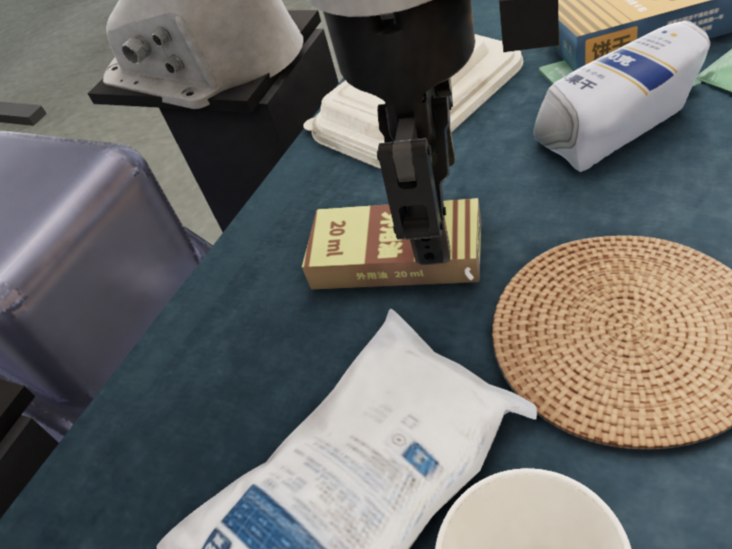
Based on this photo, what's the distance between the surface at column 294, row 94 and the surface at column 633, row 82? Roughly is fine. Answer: 36 centimetres
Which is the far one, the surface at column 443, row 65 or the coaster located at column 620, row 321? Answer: the coaster located at column 620, row 321
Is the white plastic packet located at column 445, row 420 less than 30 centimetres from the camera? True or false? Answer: false
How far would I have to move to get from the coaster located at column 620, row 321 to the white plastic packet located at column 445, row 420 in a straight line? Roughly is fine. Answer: 13 centimetres
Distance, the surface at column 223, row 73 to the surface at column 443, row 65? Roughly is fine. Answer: 39 centimetres
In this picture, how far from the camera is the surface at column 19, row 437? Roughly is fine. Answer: 46 centimetres
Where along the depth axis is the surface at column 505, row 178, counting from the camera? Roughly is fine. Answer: 53 centimetres
